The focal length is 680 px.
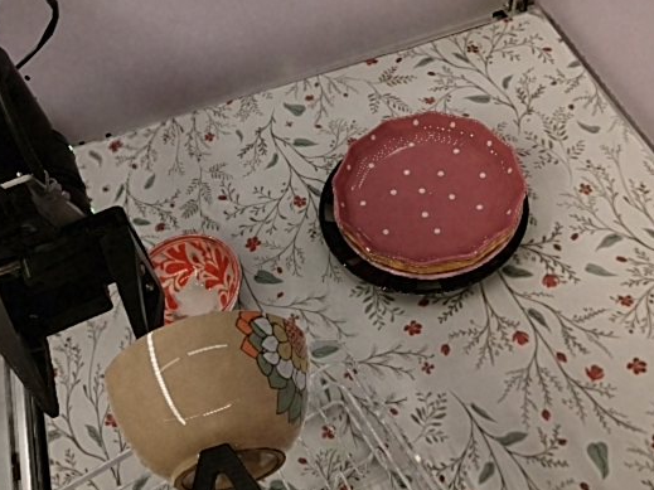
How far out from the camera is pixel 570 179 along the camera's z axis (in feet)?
2.53

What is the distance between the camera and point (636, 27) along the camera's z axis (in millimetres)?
774

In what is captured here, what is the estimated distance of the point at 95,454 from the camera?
65.4cm

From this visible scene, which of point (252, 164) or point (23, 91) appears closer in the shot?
point (23, 91)

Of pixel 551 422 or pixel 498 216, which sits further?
pixel 498 216

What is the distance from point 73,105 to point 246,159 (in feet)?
0.85

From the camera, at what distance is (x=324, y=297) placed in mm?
723

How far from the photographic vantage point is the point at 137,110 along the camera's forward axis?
0.95m

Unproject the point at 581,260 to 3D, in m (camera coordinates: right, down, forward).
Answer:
(0.265, 0.016, 0.713)

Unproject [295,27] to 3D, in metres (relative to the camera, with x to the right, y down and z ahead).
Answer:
(-0.042, -0.289, 0.924)

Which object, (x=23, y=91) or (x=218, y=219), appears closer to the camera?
(x=23, y=91)

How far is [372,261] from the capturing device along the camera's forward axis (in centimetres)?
69.1

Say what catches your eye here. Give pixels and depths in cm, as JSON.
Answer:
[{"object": "orange scalloped plate", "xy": [395, 265], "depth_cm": 67.7}, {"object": "beige brown rounded container", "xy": [169, 382], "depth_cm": 33.6}, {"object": "red scalloped plate", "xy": [455, 190], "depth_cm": 71.8}]

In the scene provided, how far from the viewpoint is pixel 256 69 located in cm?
95.9

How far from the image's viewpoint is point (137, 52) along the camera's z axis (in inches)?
34.71

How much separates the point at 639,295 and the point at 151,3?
0.64m

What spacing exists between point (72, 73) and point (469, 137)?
504mm

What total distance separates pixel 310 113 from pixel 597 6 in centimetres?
36.7
